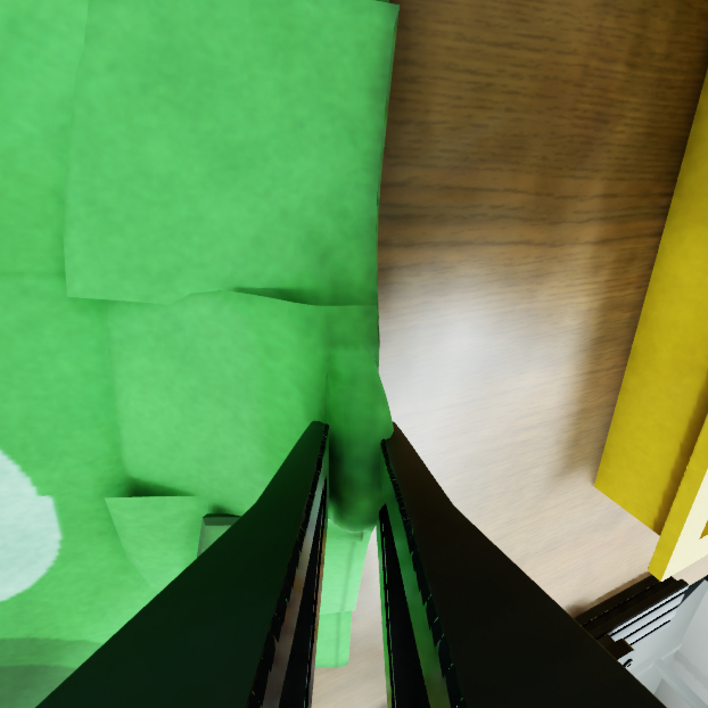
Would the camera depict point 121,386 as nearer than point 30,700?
Yes

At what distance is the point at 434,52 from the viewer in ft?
0.42

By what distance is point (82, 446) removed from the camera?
0.414 ft

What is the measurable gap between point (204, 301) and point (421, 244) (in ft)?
0.28

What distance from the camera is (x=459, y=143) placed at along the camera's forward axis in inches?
5.69

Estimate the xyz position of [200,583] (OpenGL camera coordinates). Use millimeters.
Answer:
(-17, -25, -46)

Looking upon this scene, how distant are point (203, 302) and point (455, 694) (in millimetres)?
98

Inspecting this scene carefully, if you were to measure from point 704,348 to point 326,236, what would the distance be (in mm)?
202

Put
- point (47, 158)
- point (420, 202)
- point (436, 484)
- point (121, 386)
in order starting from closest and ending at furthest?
point (436, 484), point (47, 158), point (121, 386), point (420, 202)

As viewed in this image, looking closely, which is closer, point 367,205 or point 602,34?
point 367,205

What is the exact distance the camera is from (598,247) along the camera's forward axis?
0.634 ft

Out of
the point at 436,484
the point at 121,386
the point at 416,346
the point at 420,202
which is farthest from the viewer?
the point at 416,346

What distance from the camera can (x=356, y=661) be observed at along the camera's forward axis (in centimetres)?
25.1

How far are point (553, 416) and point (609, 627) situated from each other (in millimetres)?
245

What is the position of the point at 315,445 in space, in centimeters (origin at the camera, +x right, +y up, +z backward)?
(-0.8, -1.8, -8.2)

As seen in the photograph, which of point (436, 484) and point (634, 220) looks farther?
point (634, 220)

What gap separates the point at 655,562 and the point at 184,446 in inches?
10.25

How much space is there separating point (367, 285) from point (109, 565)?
0.13m

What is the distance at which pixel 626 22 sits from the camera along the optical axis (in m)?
0.15

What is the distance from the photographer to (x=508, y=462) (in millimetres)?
232

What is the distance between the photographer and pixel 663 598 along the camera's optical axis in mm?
373

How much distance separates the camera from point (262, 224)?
0.346 ft

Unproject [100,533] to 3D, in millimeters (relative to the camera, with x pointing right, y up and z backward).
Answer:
(-85, -60, -140)
